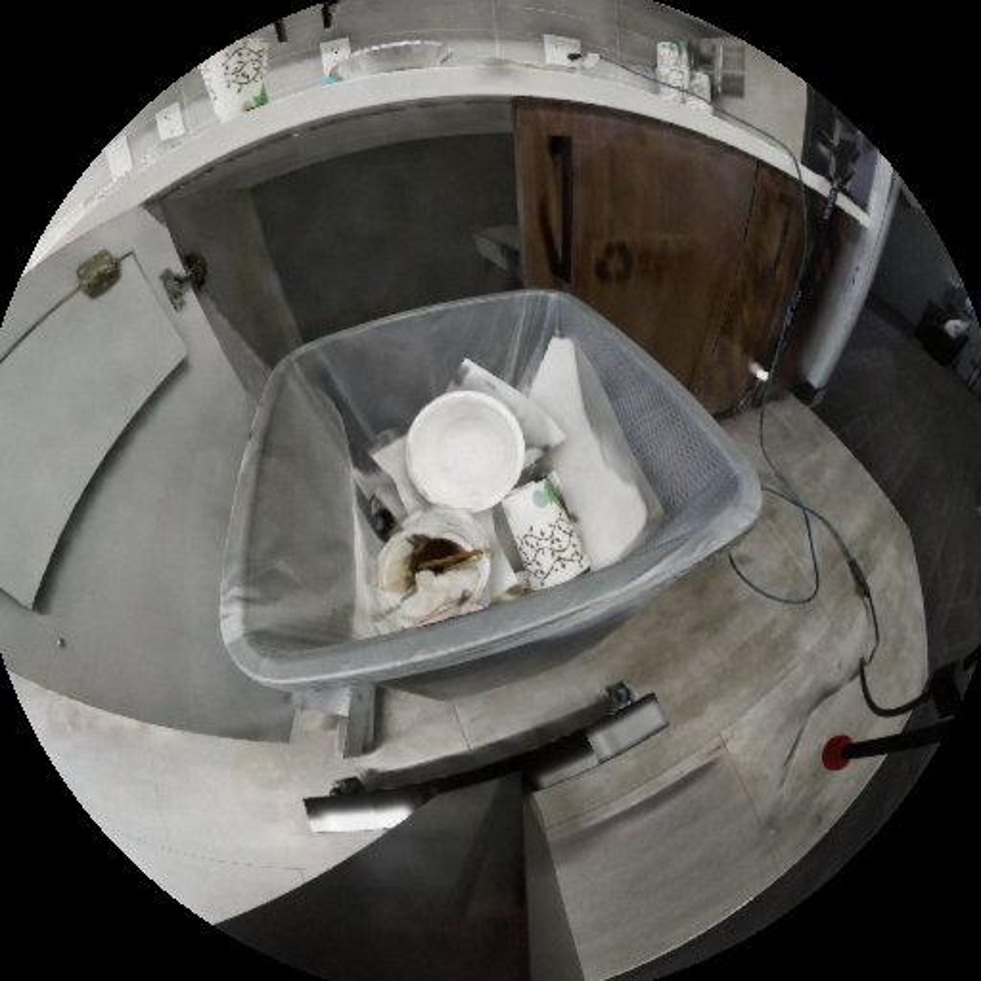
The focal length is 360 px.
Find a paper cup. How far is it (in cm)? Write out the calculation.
Pixel: (535, 520)
Opposite edges: (517, 548), (570, 522)
Apparent size = √((570 - 517)² + (548 - 522)²) = 59 px
Real size ≈ 7.0 cm
Distance from the camera = focal length · real size / apparent size = 360 · 7.0 / 59 = 42.7 cm
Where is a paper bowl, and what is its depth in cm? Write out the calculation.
Pixel: (449, 464)
Opposite edges: (422, 494), (507, 409)
Apparent size = √((507 - 422)² + (494 - 409)²) = 120 px
Real size ≈ 15.3 cm
Distance from the camera = focal length · real size / apparent size = 360 · 15.3 / 120 = 45.9 cm
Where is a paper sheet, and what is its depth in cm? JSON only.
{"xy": [554, 410], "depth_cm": 45.3}
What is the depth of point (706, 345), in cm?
68.4
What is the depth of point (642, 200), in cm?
38.5
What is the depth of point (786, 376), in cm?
93.4
